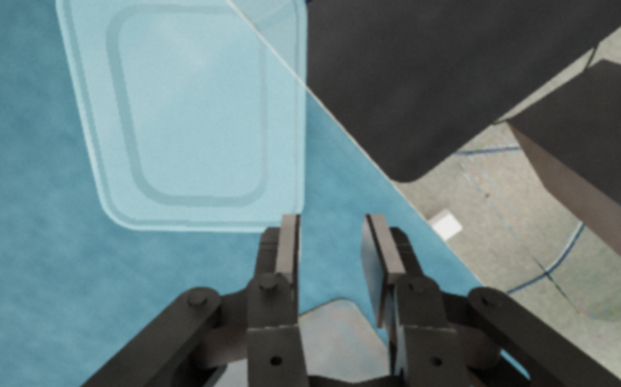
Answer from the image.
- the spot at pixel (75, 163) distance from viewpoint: 243 millimeters.
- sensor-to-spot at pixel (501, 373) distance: 118 millimeters.
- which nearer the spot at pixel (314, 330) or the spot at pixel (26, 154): The spot at pixel (26, 154).
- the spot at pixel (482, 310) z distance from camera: 111 millimeters.
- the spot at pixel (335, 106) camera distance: 803 millimeters.
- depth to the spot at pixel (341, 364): 319 millimeters.
